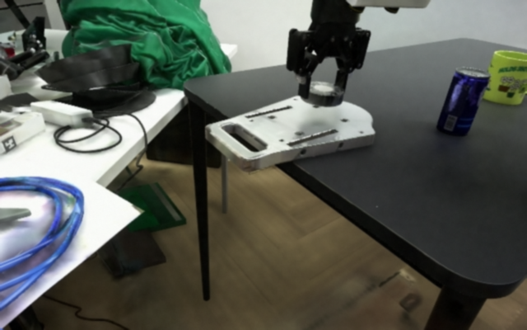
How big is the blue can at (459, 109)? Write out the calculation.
Real size ≈ 11.6 cm
Edges: (451, 135), (474, 68)
Apparent size = √((474 - 451)² + (135 - 68)²) = 71 px
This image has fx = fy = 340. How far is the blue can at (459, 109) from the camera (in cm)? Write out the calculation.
Distance from the camera = focal length × real size / apparent size = 340 × 11.6 / 71 = 55.5 cm
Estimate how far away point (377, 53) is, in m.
1.099
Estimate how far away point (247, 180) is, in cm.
179.1
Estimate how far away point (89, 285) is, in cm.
118.7
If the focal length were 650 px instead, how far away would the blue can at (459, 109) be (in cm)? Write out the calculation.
Distance from the camera = focal length × real size / apparent size = 650 × 11.6 / 71 = 106.2 cm
